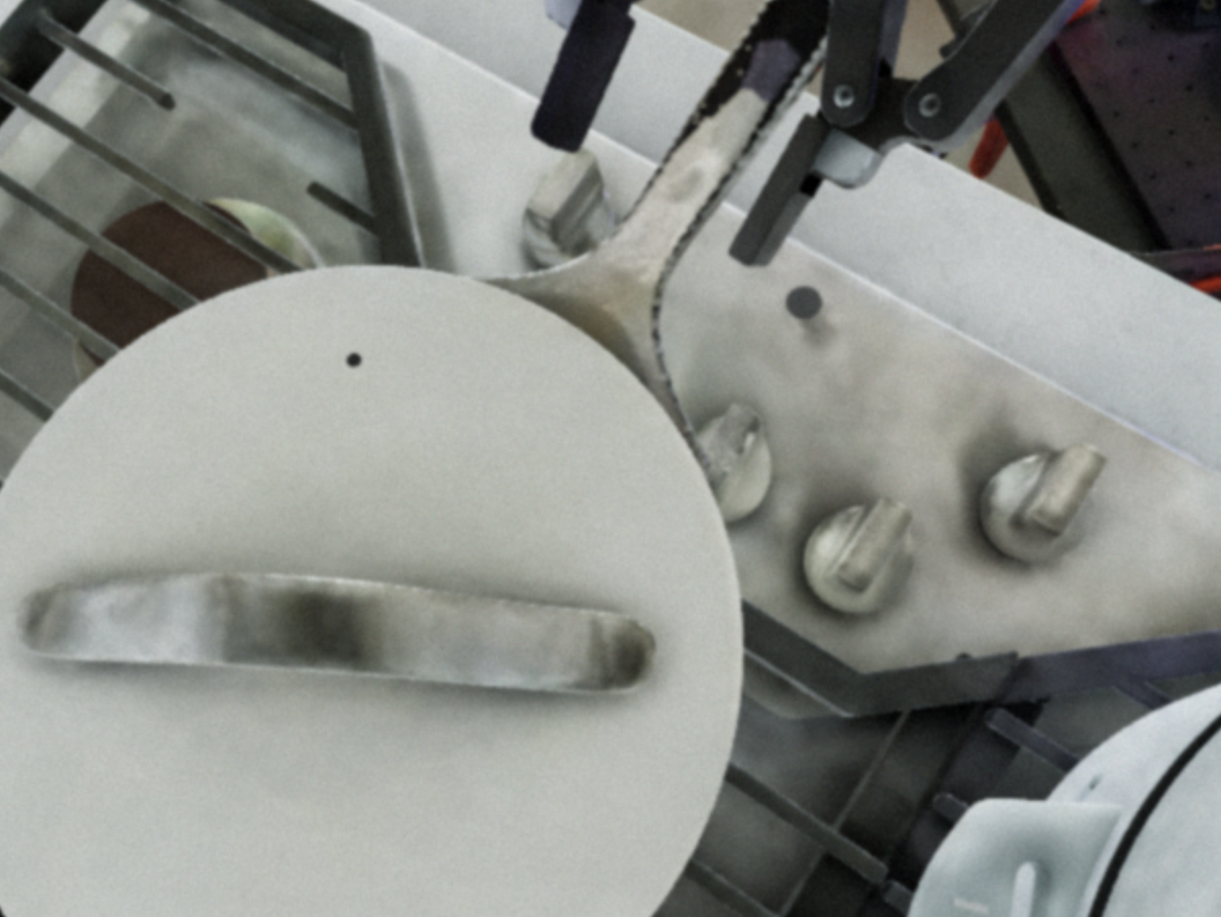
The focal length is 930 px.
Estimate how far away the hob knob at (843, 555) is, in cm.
34.4
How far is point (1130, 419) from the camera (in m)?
0.386
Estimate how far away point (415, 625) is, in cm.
20.4
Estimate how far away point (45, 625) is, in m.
0.232
